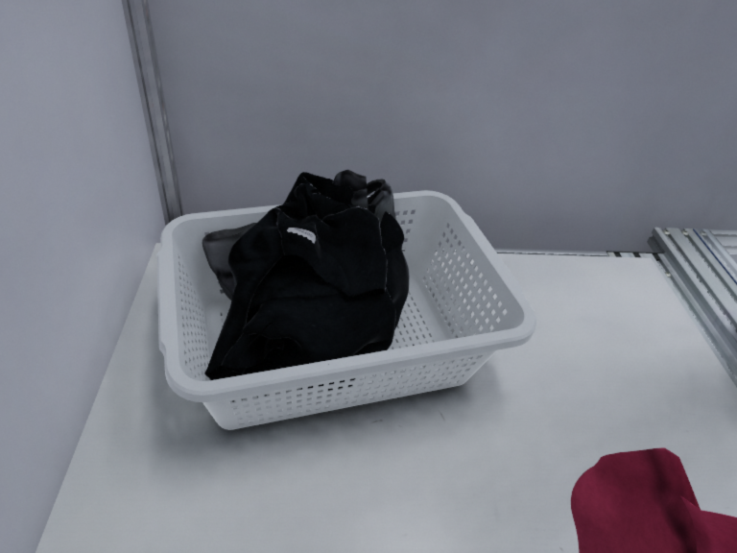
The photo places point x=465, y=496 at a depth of 530 millimeters.
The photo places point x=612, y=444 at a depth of 586 millimeters.
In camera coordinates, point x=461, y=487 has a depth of 537 millimeters.
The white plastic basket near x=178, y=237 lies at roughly 632 millimeters from the camera.
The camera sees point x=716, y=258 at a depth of 843 millimeters.
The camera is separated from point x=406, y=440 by 571 millimeters.
